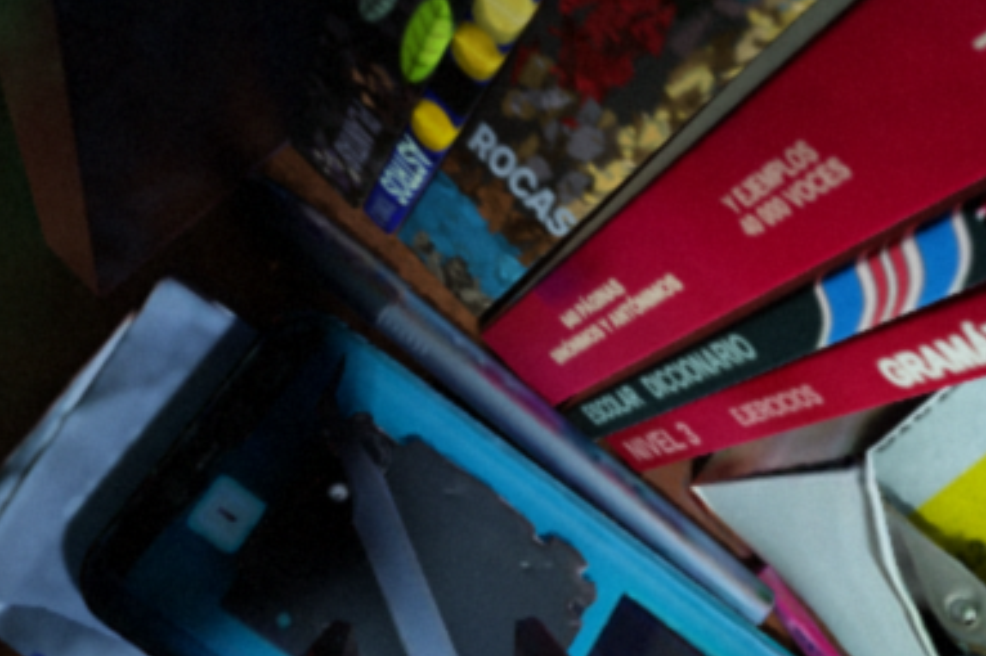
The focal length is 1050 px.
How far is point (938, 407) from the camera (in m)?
0.212
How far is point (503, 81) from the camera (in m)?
0.169
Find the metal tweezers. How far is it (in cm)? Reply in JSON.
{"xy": [410, 623], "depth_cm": 20.9}
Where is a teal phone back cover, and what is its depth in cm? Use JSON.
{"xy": [230, 443], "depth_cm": 21.5}
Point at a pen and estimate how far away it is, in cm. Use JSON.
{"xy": [580, 459], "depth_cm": 22.9}
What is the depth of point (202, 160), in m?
0.199
